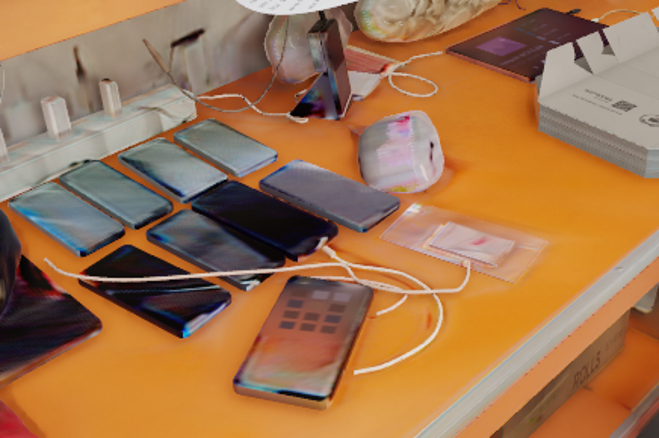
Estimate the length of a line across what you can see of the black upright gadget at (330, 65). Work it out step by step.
Real size ≈ 12.4 cm
Edges: (318, 119), (338, 30)
Apparent size = √((338 - 318)² + (119 - 30)²) = 91 px
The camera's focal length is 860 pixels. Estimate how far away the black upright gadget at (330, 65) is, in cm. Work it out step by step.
Depth = focal length × real size / apparent size = 860 × 12.4 / 91 = 117.2 cm
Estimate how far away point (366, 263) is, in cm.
90.1
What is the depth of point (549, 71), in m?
1.140
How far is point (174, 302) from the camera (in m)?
0.841
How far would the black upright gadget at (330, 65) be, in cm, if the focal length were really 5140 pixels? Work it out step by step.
Depth = focal length × real size / apparent size = 5140 × 12.4 / 91 = 700.4 cm
